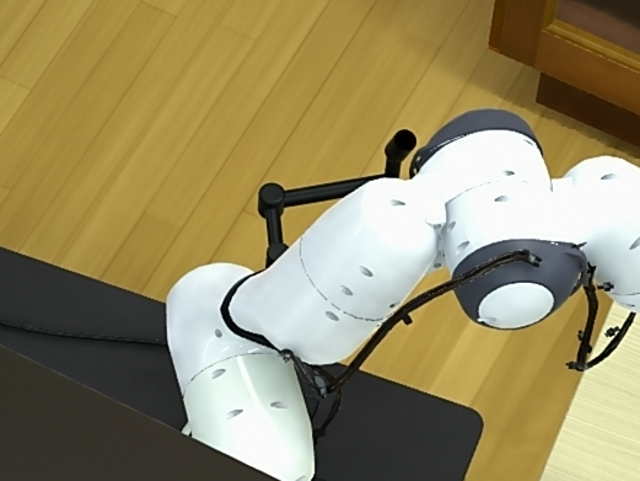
Query: Estimate the distance from the camera to point [92, 217]. (Unit: feet)
Result: 16.8
Query: How far away does point [317, 420] sit from the point where this was shot? (Unit: feet)
Result: 13.3
Query: Compute the depth of point [240, 282] in camera coordinates. (Unit: feet)
Result: 11.7
Query: Figure out the depth difference between point [152, 110] and the closer point [366, 315]
(Unit: feet)
Result: 5.8
Query: What distance separates point [144, 92] from the camera? (Unit: feet)
Result: 17.2
Query: Can you tell how far point [362, 122] is from the camera? (Unit: feet)
Result: 17.2
Query: How far does point [92, 217] sit from point [366, 315]? (Unit: feet)
Result: 5.6
